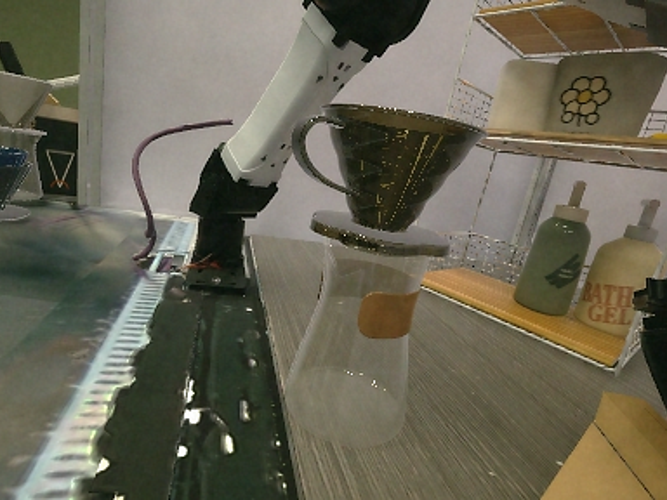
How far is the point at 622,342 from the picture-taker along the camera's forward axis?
50.6 centimetres

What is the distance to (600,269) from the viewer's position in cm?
52.8

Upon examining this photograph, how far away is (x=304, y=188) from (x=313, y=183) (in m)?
0.023

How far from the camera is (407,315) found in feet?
0.817

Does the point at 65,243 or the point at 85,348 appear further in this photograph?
the point at 65,243

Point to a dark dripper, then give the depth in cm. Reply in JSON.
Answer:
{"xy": [383, 177], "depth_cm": 22.2}

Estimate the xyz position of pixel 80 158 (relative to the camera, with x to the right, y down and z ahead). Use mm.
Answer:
(-486, -175, 712)

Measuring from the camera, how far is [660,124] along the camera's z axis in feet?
2.474

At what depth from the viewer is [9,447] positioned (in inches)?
7.64

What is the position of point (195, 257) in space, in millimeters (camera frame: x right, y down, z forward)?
(-183, 10, 496)

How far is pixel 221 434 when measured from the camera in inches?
9.21

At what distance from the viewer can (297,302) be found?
0.468 m

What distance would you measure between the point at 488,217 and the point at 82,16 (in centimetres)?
97.0

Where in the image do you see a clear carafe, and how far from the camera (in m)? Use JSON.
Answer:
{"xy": [376, 308], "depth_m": 0.236}

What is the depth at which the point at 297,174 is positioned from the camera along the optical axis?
836mm

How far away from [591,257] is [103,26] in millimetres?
1080

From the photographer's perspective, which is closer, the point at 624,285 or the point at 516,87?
the point at 624,285

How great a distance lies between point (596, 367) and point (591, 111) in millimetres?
325

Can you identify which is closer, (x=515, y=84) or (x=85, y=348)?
(x=85, y=348)
